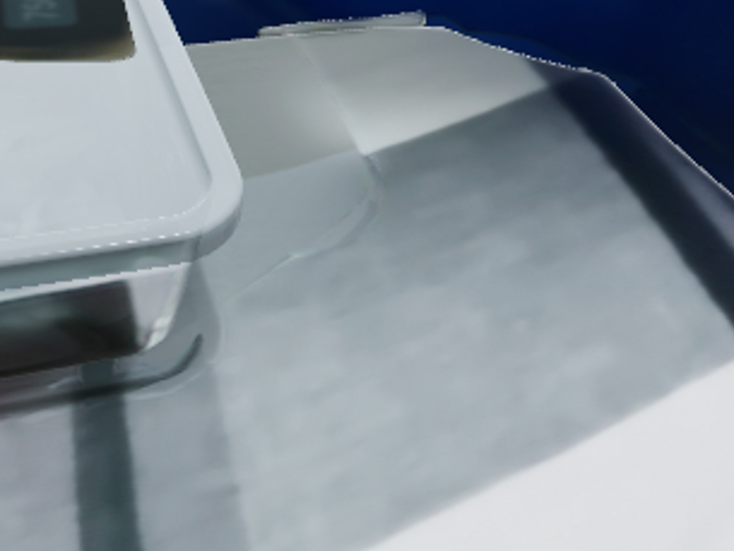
Q1. How far apart are pixel (723, 70) and pixel (684, 205) in real space, point to point? (in centimetres)
A1. 28.1 centimeters

Q2. Where along the depth axis is pixel (367, 210), counting from the camera? (in centimetres)
A2. 27.0 centimeters

Q3. What's the distance to pixel (143, 465) from the camera position? (in centimetres)
A3. 18.8 centimeters

Q4. Check whether pixel (6, 506) lies at a greater depth than pixel (723, 70). Reply YES or NO.
A4. NO

Q5. From where this photo was taken, how far away is pixel (684, 205)? (in centimetres)
A5. 30.0 centimeters

Q6. Depth to pixel (448, 470), please. (in centimetres)
A6. 20.6 centimeters

Q7. Can you tell if pixel (682, 388) is more than 10 centimeters away from the camera? Reply YES or NO.
A7. YES

